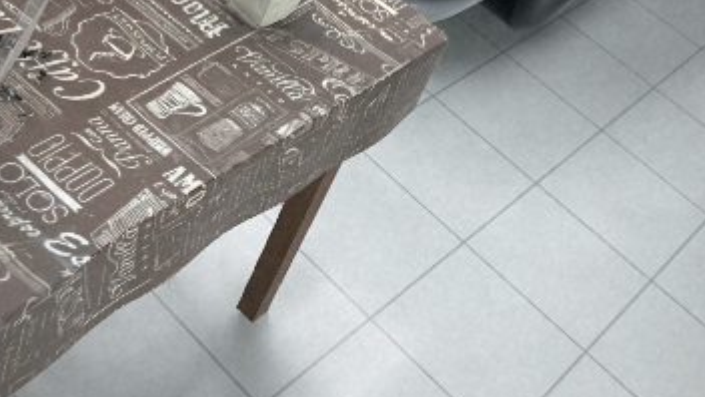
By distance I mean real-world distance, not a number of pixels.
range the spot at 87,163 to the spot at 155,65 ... 187 mm.
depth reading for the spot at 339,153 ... 1322 mm.
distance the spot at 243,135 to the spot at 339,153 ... 229 mm.
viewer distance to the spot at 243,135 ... 1120 mm.
